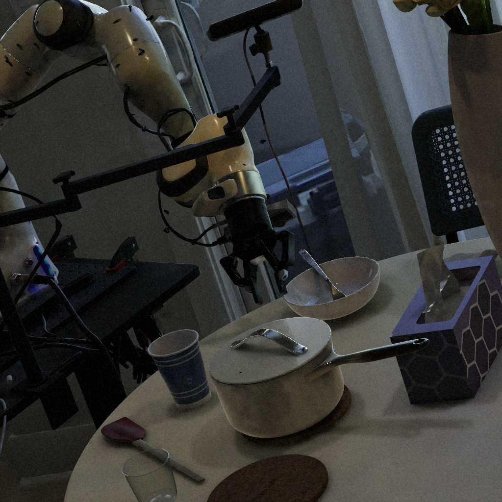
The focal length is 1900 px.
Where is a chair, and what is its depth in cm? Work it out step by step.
Location: (434, 171)
Opposite edges: (425, 111), (459, 231)
Apparent span = sqrt((459 - 425)^2 + (231 - 111)^2) = 125 px
True span: about 25.4 cm
Distance = focal length * true span / apparent span = 1900 * 25.4 / 125 = 386.1 cm
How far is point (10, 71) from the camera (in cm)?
361.5
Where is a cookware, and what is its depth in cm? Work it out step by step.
Location: (262, 347)
Opposite edges: (208, 371), (331, 330)
Apparent span = sqrt((331 - 208)^2 + (371 - 330)^2) = 130 px
True span: about 20.2 cm
Distance = focal length * true span / apparent span = 1900 * 20.2 / 130 = 295.2 cm
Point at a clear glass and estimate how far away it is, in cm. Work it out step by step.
Location: (160, 484)
Opposite edges: (128, 482), (172, 472)
Apparent span = sqrt((172 - 128)^2 + (482 - 472)^2) = 45 px
True span: about 6.9 cm
Distance = focal length * true span / apparent span = 1900 * 6.9 / 45 = 291.3 cm
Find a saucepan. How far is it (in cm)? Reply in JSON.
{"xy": [304, 388], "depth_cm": 291.2}
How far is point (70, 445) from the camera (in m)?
4.784
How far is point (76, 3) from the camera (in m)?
3.501
